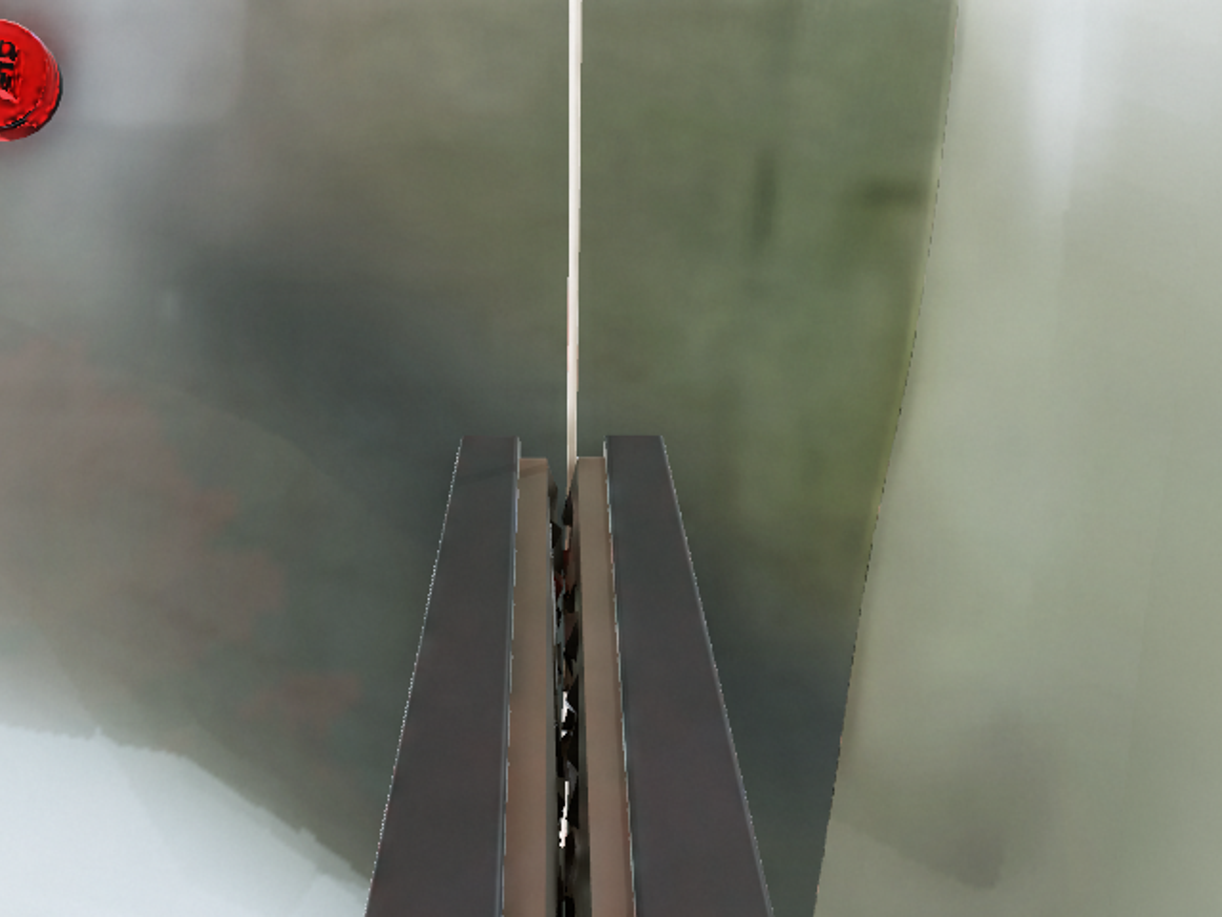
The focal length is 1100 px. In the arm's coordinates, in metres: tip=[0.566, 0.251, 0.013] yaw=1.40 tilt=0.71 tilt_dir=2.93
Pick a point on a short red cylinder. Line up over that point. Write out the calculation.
Short red cylinder: at (29, 106)
Where the gripper would land: (541, 549)
Gap right in the image: about -0.059 m
Gap up in the image: about 0.051 m
Image right, in the arm's axes = (cos(yaw), sin(yaw)) = (cos(1.40), sin(1.40)) = (0.170, 0.985)
Image up, in the arm's axes = (-sin(yaw), cos(yaw)) = (-0.985, 0.170)
Move = gap right * image right + gap up * image up = -0.059 * (0.170, 0.985) + 0.051 * (-0.985, 0.170) = (-0.060, -0.049) m
Target = tip + move = (0.566, 0.251) + (-0.060, -0.049) = (0.506, 0.202) m
Length of the move = sqrt((-0.060)^2 + (-0.049)^2) = 0.077 m
Already lined up (within 0.02 m)? 0.077 >= 0.02, so no
